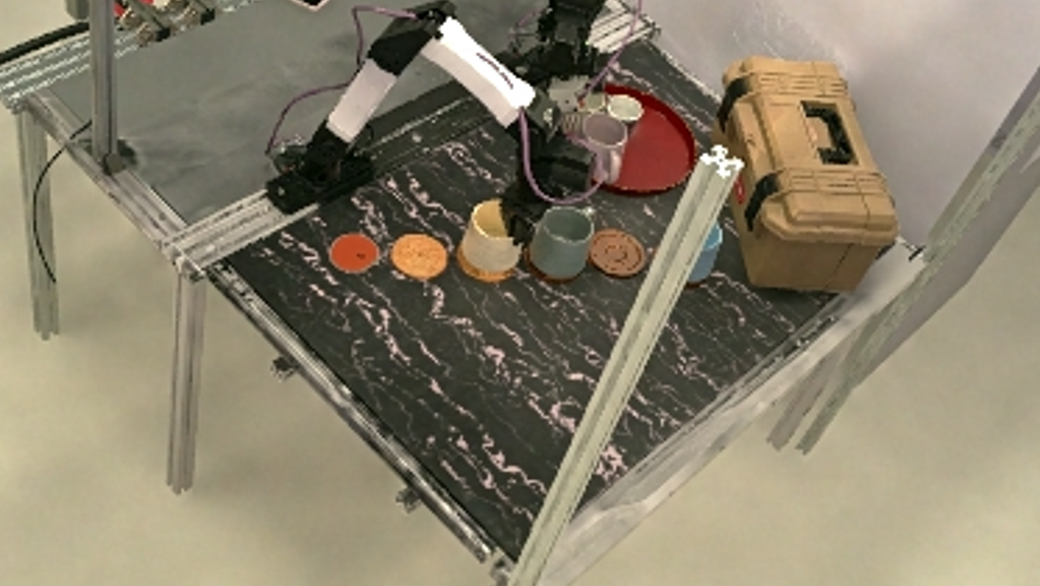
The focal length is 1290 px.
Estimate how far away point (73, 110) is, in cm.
230.4
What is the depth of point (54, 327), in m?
2.85
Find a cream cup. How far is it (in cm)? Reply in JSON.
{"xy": [489, 230], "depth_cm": 229.3}
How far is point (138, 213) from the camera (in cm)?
218.1
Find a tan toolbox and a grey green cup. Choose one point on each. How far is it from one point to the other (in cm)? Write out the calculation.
Tan toolbox: pixel (826, 230), depth: about 223.4 cm
Grey green cup: pixel (561, 260), depth: about 223.3 cm
Offset across the image: about 46.2 cm
Depth offset = 223.4 - 223.3 = 0.1 cm
Distance = sqrt(offset across the image^2 + depth offset^2) = sqrt(46.2^2 + 0.1^2) = 46.2 cm
